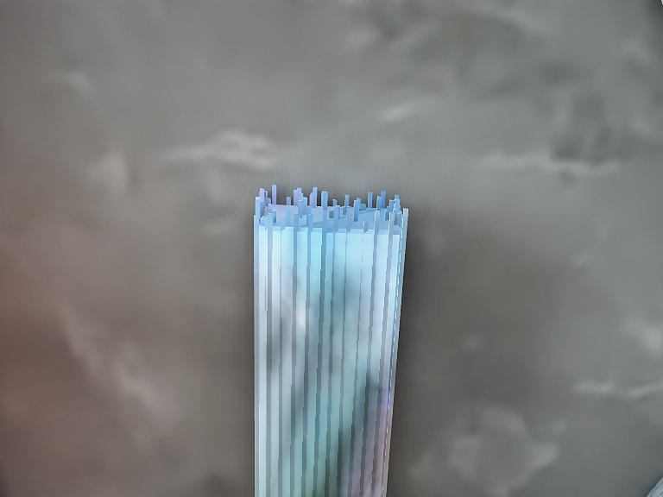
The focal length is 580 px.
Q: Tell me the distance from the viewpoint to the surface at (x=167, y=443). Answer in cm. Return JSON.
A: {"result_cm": 12.6}
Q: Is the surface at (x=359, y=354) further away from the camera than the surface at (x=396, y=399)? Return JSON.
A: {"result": false}
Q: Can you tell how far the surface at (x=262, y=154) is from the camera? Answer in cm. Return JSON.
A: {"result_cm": 10.7}
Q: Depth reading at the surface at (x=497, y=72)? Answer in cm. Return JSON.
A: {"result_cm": 10.3}
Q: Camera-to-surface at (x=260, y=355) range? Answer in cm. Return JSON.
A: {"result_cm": 10.1}
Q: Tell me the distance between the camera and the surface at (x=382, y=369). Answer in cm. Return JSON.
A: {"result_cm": 10.2}
